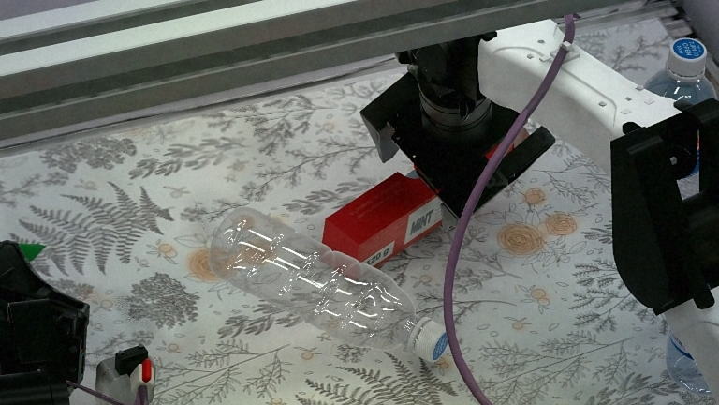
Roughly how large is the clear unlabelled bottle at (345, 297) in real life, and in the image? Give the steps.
Actual size ≈ 18.8 cm
Edges: (215, 232), (418, 334)
Size in pixels = √((418 − 215)² + (334 − 232)²) = 227 px
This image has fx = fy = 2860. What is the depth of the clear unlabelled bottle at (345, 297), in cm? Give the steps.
Distance = focal length × actual size / size in pixels = 2860 × 18.8 / 227 = 236.9 cm
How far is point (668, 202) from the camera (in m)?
1.983
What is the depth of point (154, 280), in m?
2.349
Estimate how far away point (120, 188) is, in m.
2.428
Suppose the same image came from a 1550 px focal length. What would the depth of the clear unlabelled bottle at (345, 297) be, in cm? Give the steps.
Distance = focal length × actual size / size in pixels = 1550 × 18.8 / 227 = 128.4 cm
